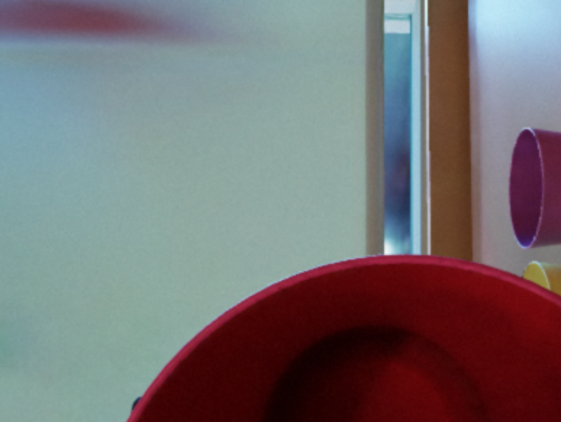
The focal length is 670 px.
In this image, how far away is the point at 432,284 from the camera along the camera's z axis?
0.335 ft

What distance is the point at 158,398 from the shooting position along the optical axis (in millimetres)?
90

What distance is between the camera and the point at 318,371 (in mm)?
165

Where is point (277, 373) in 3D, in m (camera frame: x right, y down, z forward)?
(0.000, 0.038, 0.157)

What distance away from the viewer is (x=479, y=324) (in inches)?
4.64

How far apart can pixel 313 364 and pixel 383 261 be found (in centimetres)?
8.9

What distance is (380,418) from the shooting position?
0.530 ft

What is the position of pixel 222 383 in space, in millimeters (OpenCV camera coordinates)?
(-10, 30, 116)

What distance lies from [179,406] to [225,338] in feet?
0.043

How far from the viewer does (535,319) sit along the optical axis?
9.6cm

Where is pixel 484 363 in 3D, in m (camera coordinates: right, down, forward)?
(0.044, 0.033, 0.140)

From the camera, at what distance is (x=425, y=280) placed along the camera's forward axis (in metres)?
0.100

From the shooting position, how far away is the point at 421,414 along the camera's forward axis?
0.161m

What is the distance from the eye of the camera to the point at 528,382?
122 millimetres
